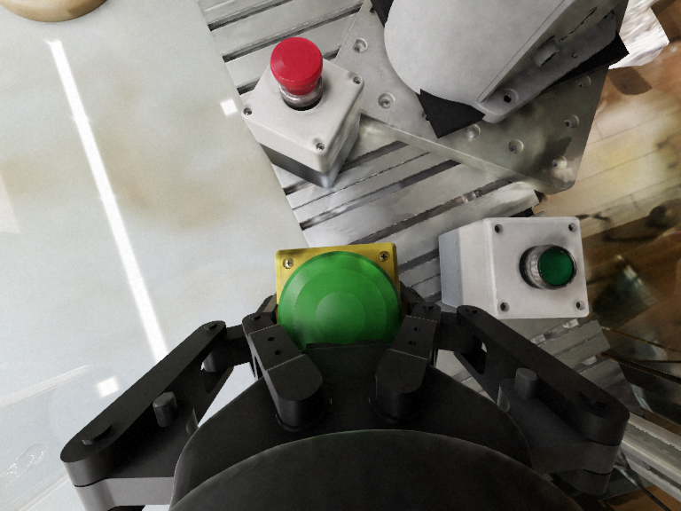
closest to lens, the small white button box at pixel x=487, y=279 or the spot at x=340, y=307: spot at x=340, y=307
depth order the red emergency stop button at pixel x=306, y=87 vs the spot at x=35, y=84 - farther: spot at x=35, y=84
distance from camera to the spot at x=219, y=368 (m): 0.10
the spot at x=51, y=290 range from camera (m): 0.21
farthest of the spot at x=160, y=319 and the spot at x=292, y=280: spot at x=160, y=319
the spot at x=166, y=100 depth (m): 0.23
